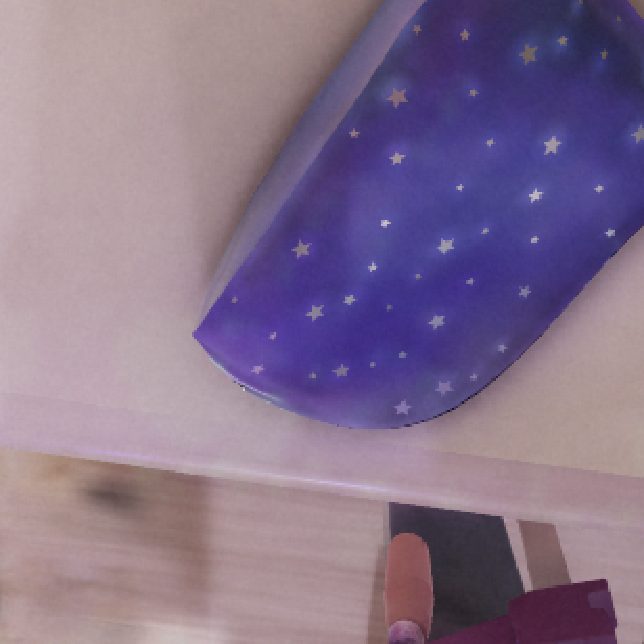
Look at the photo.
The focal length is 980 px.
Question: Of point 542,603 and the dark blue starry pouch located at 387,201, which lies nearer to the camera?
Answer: Going with the dark blue starry pouch located at 387,201.

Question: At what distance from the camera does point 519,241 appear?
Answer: Close to 0.357 m.

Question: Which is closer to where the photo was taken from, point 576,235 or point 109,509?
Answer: Point 576,235 is nearer the lens.

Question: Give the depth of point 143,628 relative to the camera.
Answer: Maybe 1.326 m.

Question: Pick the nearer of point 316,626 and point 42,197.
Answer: Point 42,197 is closer to the camera.

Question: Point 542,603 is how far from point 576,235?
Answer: ~0.187 m

